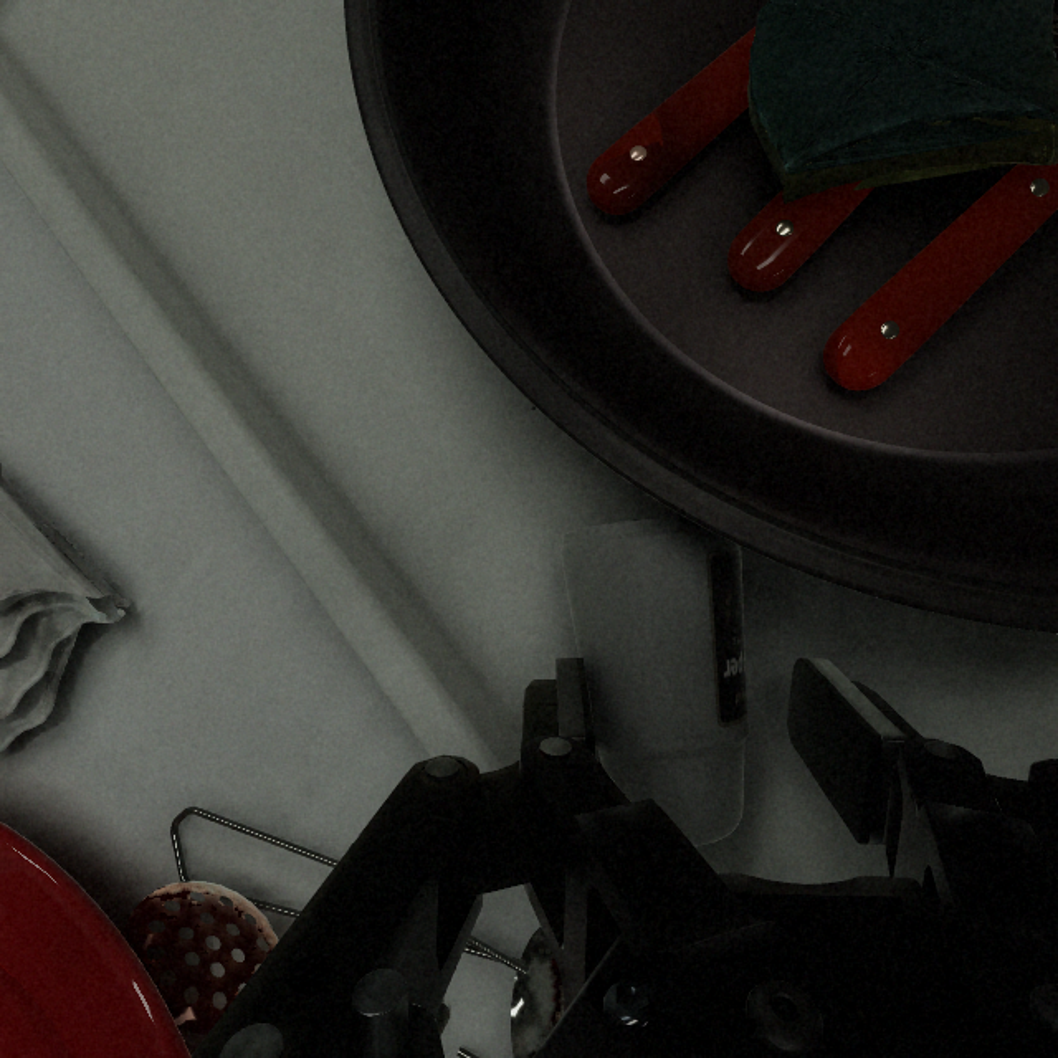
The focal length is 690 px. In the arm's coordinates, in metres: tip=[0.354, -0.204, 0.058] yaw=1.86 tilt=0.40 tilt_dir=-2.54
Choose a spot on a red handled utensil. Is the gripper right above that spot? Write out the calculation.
Red handled utensil: at (1014, 207)
Where the gripper would land: (678, 685)
Gap right in the picture ≈ 0.082 m
Gap up in the picture ≈ 0.118 m
Picture right, in the arm's axes = (cos(yaw), sin(yaw)) = (cos(1.86), sin(1.86)) = (-0.285, 0.958)
Picture up, in the arm's axes = (-sin(yaw), cos(yaw)) = (-0.958, -0.285)
Move = gap right × picture right + gap up × picture up = 0.082 × (-0.285, 0.958) + 0.118 × (-0.958, -0.285) = (-0.136, 0.045) m
New position = tip + move = (0.354, -0.204) + (-0.136, 0.045) = (0.218, -0.159) m
Length of the move = √((-0.136)² + 0.045²) = 0.143 m
Lined up (within 0.02 m)? 0.143 ≥ 0.02, so no
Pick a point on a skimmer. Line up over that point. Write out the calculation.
Skimmer: at (141, 939)
Where the gripper would land: (678, 685)
Gap right in the picture ≈ -0.146 m
Gap up in the picture ≈ -0.070 m
Picture right, in the arm's axes = (cos(yaw), sin(yaw)) = (cos(1.86), sin(1.86)) = (-0.285, 0.958)
Picture up, in the arm's axes = (-sin(yaw), cos(yaw)) = (-0.958, -0.285)
Move = gap right × picture right + gap up × picture up = -0.146 × (-0.285, 0.958) + (-0.070) × (-0.958, -0.285) = (0.109, -0.120) m
New position = tip + move = (0.354, -0.204) + (0.109, -0.120) = (0.463, -0.324) m
Length of the move = √(0.109² + (-0.120)²) = 0.162 m
Lined up before the move (within 0.02 m)? 0.162 ≥ 0.02, so no
